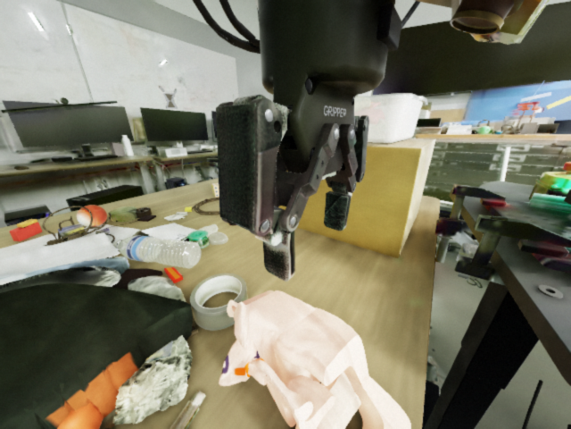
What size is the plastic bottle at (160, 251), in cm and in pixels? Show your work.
Physical size ≈ 19.9 cm
Opposite edges: (117, 246), (200, 256)
Apparent size = sqrt((200 - 117)^2 + (256 - 246)^2) = 84 px
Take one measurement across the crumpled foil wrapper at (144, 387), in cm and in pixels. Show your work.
Physical size ≈ 5.3 cm
Opposite edges: (134, 373), (162, 410)
Apparent size = sqrt((162 - 134)^2 + (410 - 373)^2) = 46 px
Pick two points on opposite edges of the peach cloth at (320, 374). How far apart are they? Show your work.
Physical size ≈ 18.4 cm
Opposite edges: (235, 336), (404, 412)
Apparent size = sqrt((404 - 235)^2 + (412 - 336)^2) = 185 px
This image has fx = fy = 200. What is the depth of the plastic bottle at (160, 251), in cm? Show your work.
Distance = focal length * physical size / apparent size = 200 * 19.9 / 84 = 47.4 cm
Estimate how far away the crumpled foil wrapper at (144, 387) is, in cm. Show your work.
Distance = focal length * physical size / apparent size = 200 * 5.3 / 46 = 23.0 cm
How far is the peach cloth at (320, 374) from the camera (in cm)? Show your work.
Distance = focal length * physical size / apparent size = 200 * 18.4 / 185 = 19.9 cm
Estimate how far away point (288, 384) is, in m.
0.195
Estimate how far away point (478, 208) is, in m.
0.480
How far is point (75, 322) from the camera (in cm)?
21.0
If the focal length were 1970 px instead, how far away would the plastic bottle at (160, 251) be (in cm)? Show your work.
Distance = focal length * physical size / apparent size = 1970 * 19.9 / 84 = 466.7 cm
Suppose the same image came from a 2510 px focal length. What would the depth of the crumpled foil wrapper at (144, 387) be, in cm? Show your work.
Distance = focal length * physical size / apparent size = 2510 * 5.3 / 46 = 289.2 cm
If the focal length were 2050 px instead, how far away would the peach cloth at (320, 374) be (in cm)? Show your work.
Distance = focal length * physical size / apparent size = 2050 * 18.4 / 185 = 203.9 cm
